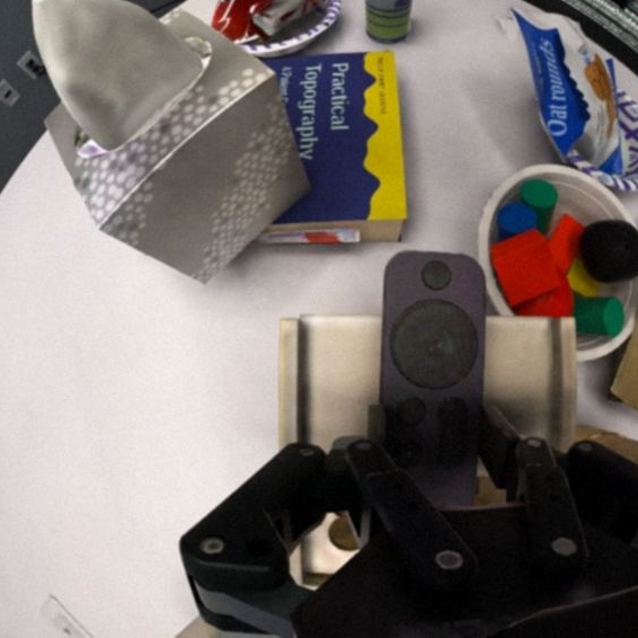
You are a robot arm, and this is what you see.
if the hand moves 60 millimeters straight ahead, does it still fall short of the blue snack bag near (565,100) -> Yep.
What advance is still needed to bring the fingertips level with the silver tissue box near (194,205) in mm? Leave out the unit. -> 38
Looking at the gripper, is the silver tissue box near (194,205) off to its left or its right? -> left
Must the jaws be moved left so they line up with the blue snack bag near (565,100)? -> Nope.
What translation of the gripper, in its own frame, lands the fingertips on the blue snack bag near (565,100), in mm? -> 139 to the right; 212 up; 122 forward
